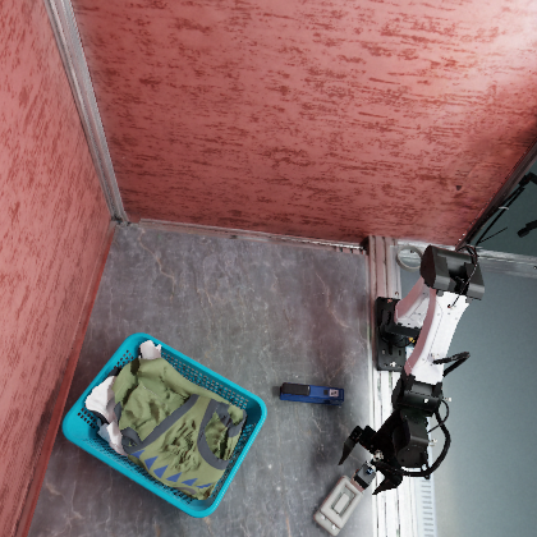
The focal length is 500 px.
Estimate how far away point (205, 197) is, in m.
1.354
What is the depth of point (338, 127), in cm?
111.1
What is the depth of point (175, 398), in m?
1.087
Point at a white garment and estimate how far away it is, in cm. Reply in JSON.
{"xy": [108, 423], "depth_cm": 105.1}
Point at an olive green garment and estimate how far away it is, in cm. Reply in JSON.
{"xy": [179, 450], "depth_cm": 100.1}
